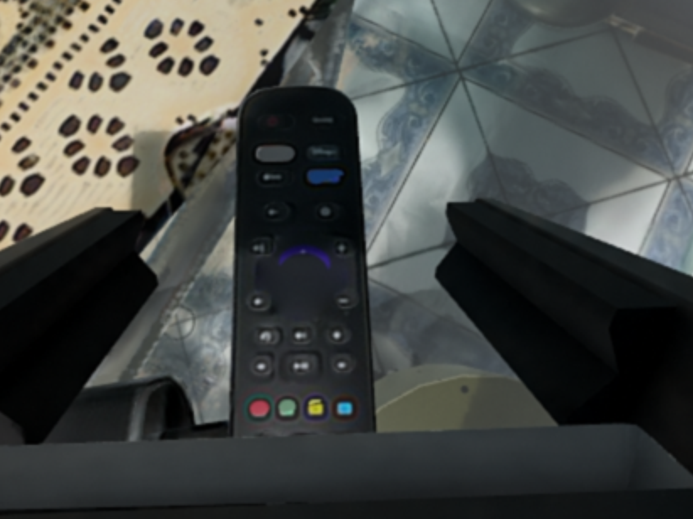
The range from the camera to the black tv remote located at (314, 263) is 12.8 cm.
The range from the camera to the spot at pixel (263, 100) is 14.0 cm.
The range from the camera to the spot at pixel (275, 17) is 16.3 cm.
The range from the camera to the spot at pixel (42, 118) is 13.8 cm.
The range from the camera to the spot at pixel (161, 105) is 14.7 cm.
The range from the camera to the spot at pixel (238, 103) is 15.3 cm.
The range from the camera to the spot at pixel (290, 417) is 11.4 cm.
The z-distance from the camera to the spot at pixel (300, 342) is 12.0 cm.
